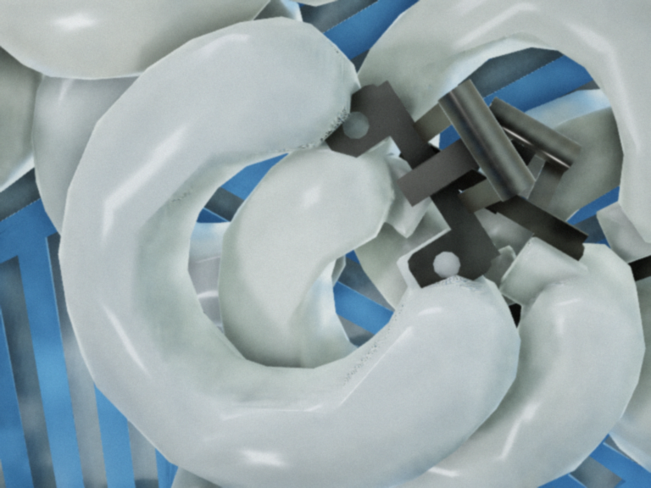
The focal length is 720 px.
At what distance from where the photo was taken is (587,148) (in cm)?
7.9

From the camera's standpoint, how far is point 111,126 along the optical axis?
0.060m

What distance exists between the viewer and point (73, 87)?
7.9 centimetres

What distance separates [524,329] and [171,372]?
3.2 centimetres

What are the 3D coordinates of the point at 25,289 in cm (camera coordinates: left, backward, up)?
(4.3, -10.4, -0.7)

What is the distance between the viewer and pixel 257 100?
5.8 cm

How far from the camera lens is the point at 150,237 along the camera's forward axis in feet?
0.203

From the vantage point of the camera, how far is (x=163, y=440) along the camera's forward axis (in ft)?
0.206

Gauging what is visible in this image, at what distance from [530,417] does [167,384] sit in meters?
0.034

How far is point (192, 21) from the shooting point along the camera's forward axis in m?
0.062

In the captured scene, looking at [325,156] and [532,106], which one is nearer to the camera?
[325,156]

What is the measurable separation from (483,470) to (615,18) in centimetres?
4.5

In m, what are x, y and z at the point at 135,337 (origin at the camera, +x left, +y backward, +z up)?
(0.016, -0.062, -0.008)

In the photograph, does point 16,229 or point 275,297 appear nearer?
point 275,297

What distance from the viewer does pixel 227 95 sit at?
2.29 inches

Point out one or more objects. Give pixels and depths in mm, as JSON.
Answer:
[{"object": "float", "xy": [135, 278], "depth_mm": 62}, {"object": "blue plastic basket", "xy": [24, 238], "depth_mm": 100}]

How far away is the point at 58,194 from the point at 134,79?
17 mm
